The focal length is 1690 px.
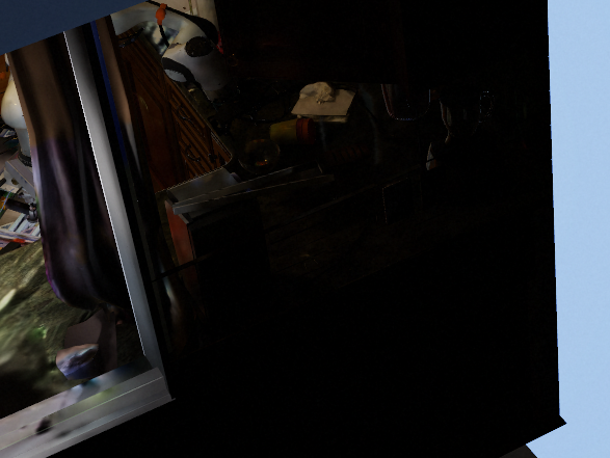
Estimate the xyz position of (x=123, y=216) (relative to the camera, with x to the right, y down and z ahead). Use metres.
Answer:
(-0.402, -0.028, 3.739)

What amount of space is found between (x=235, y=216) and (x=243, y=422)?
2.279ft

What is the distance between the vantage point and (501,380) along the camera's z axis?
4.932 m

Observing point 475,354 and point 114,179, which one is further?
point 475,354

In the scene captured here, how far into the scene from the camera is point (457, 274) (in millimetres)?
4587

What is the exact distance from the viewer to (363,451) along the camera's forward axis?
482.7 cm

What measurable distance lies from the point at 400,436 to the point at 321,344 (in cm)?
52.3

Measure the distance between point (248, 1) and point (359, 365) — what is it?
1102 mm

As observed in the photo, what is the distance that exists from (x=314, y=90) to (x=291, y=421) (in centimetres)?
101.0

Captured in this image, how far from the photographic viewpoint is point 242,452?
15.081ft

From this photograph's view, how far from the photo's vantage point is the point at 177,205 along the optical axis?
4.095m

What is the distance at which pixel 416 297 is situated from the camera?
14.969ft

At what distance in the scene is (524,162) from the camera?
15.129ft

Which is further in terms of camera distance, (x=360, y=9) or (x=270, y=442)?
(x=270, y=442)

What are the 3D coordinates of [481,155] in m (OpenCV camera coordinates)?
(0.474, -0.198, 4.519)

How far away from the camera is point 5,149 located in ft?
16.679
